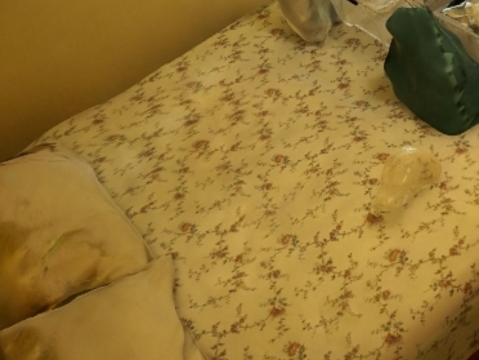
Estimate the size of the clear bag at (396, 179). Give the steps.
True size ≈ 20.0 cm
Edges: (376, 195), (432, 154)
Size in the image = √((432 - 376)² + (195 - 154)²) = 69 px
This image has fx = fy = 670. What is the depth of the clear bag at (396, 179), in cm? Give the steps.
Depth = focal length · true size / size in the image = 670 · 20.0 / 69 = 194.2 cm
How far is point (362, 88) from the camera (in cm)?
237.6
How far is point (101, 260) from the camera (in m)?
1.83
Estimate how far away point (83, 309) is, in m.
1.72
